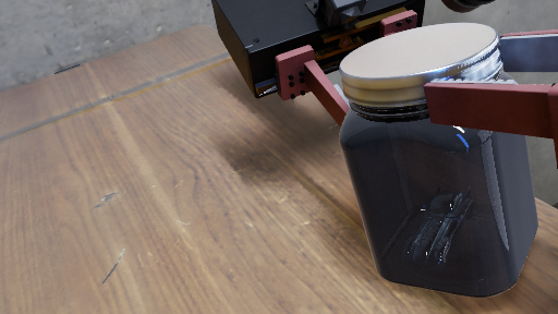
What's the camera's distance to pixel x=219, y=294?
0.353 metres.
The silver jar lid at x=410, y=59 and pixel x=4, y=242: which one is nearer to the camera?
The silver jar lid at x=410, y=59.
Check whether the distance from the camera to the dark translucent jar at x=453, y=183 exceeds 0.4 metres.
No.
